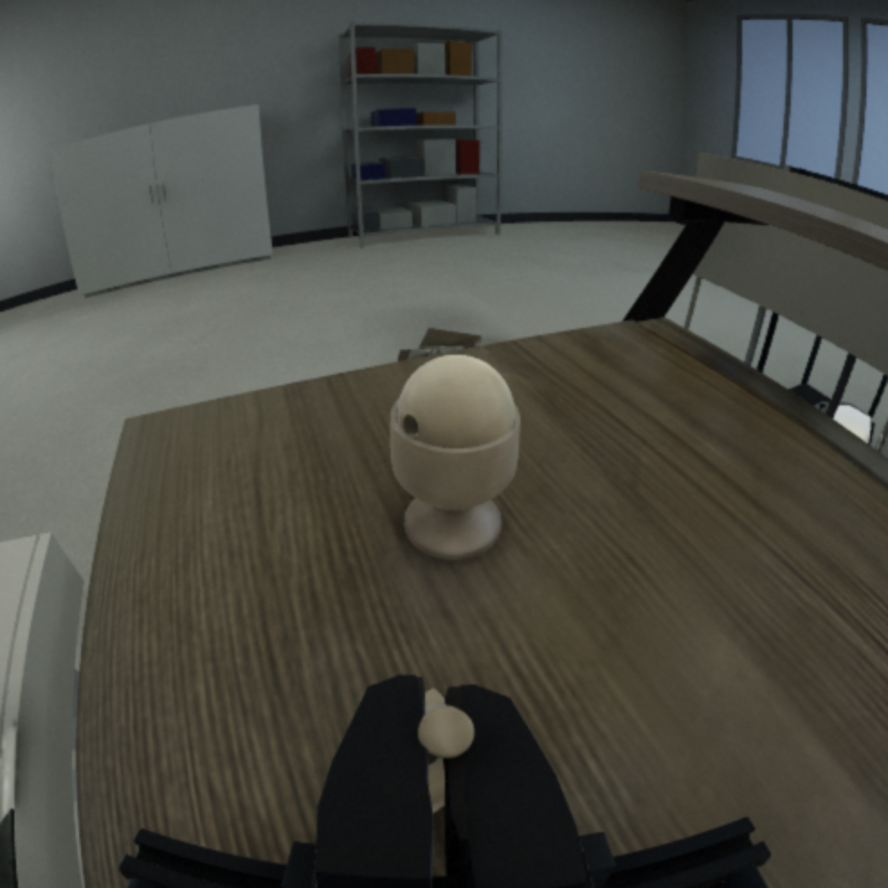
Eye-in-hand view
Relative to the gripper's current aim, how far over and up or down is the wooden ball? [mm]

left: 2, then up: 60

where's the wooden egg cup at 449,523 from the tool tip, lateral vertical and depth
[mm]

right: 5, then up: 9, then forward: 105

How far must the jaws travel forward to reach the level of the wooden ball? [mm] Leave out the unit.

77

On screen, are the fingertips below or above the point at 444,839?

above

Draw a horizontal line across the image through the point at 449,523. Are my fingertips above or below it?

below

